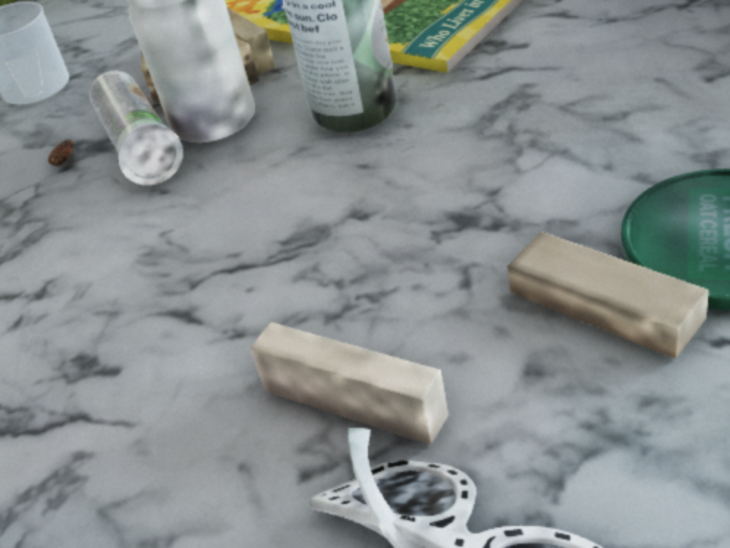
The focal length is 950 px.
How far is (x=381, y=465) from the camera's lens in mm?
340

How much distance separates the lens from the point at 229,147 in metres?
0.52

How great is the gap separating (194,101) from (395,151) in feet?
0.37

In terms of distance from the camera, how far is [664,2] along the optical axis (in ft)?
1.83

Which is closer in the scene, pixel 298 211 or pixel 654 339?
pixel 654 339

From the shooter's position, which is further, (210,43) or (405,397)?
(210,43)

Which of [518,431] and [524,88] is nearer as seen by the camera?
[518,431]

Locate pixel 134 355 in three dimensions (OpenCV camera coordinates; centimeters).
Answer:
(-9.9, 3.5, 41.0)

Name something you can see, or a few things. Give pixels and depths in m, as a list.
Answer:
- green bottle [354, 60]: 0.482 m
- white jar [201, 24]: 0.486 m
- small tube [106, 100]: 0.529 m
- wooden block [562, 268]: 0.380 m
- measuring cup [19, 63]: 0.574 m

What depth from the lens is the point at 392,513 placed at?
11.64 inches

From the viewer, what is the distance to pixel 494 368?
36.8 centimetres

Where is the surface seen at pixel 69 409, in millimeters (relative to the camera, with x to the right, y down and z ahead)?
(-122, 56, 392)

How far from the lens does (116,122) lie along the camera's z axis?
0.51 metres

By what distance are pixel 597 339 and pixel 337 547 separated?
5.10 inches

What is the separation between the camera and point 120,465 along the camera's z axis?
14.36 inches

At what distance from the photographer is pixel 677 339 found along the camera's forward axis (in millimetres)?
348

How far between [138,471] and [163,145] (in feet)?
0.65

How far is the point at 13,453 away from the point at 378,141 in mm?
237
